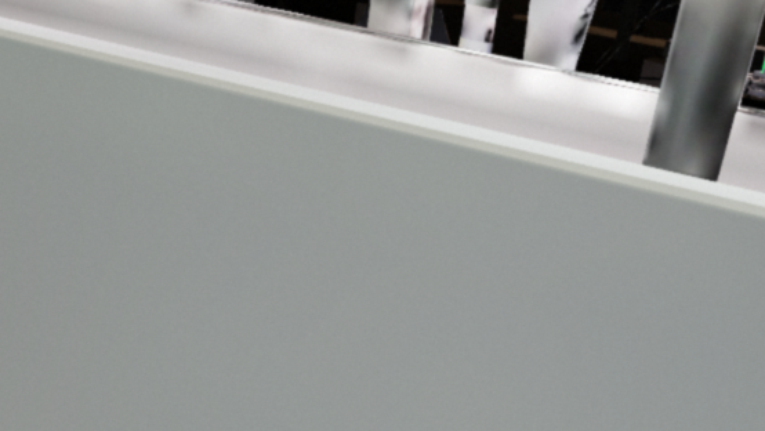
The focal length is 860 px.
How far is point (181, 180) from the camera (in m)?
0.725
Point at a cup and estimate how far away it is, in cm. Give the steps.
Position in the image: (572, 2)
Opposite edges: (530, 2), (592, 15)
Apparent span = sqrt((592 - 530)^2 + (15 - 2)^2) = 63 px
True span ≈ 6.2 cm
Distance from the camera = focal length * true span / apparent span = 860 * 6.2 / 63 = 84.6 cm
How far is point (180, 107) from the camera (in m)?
0.707
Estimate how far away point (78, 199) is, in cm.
76.6
